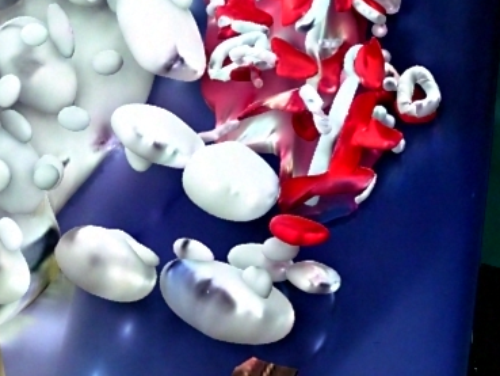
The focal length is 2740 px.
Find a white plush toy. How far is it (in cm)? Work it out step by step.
Position in the image: (250, 311)
Endpoints: (168, 304), (327, 266)
Apparent size = √((327 - 168)² + (304 - 266)²) = 163 px
Actual size ≈ 15.7 cm
Depth = focal length · actual size / apparent size = 2740 · 15.7 / 163 = 263.9 cm
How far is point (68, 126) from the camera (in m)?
2.690
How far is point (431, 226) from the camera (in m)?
2.690
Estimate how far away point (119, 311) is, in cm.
262.9
